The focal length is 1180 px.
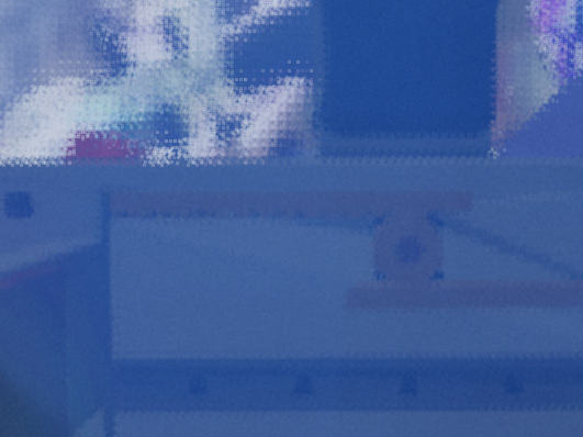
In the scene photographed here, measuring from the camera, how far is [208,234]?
0.09 m

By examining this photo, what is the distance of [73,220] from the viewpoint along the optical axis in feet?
0.29

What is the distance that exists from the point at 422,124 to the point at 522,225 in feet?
0.04

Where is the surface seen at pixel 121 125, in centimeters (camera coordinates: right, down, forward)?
(-1.2, -0.7, 8.6)

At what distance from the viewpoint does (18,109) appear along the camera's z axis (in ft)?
0.28

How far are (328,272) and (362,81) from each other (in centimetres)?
1.5

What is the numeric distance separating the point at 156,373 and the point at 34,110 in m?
0.02

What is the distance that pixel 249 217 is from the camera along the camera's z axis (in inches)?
3.46

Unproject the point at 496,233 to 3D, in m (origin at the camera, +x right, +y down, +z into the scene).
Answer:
(0.015, 0.001, 0.087)

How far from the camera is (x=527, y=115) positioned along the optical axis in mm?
83

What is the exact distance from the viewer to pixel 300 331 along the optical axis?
0.09 m

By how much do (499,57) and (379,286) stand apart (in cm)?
2.0

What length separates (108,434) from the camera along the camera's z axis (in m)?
0.10

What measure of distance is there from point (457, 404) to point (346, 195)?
20mm

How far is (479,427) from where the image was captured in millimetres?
94

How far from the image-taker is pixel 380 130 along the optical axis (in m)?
0.09

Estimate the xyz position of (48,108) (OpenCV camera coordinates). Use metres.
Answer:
(-0.017, -0.008, 0.086)

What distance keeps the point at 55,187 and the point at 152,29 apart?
0.047ft
